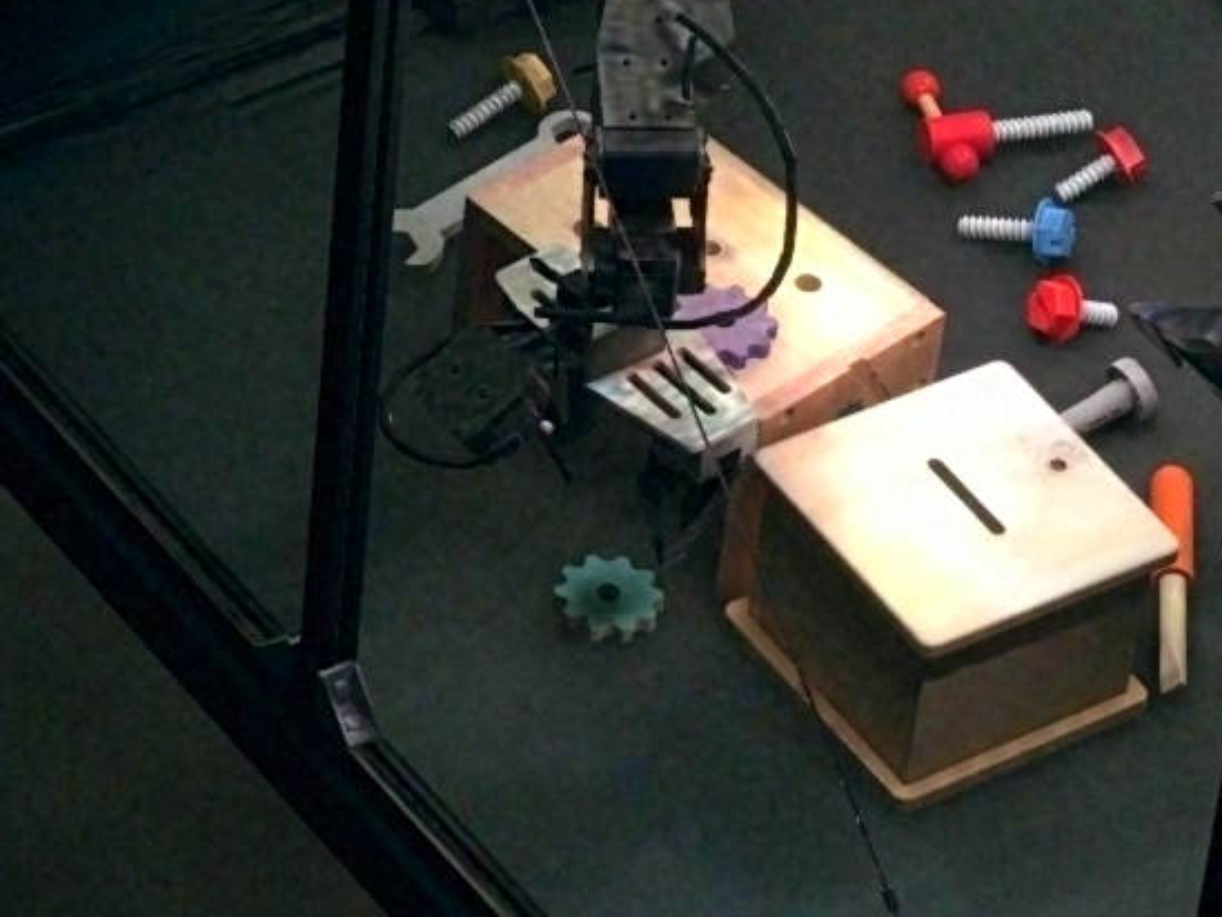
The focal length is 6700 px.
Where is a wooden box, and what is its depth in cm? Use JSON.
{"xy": [913, 608], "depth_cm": 311.3}
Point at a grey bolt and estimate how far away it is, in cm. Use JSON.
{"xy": [1127, 399], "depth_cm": 337.8}
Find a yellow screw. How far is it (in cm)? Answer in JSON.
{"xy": [530, 79], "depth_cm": 349.6}
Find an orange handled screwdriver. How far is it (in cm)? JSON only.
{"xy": [1174, 508], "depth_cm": 332.2}
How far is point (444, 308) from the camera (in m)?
3.40
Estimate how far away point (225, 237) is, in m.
3.42
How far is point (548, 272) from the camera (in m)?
3.09
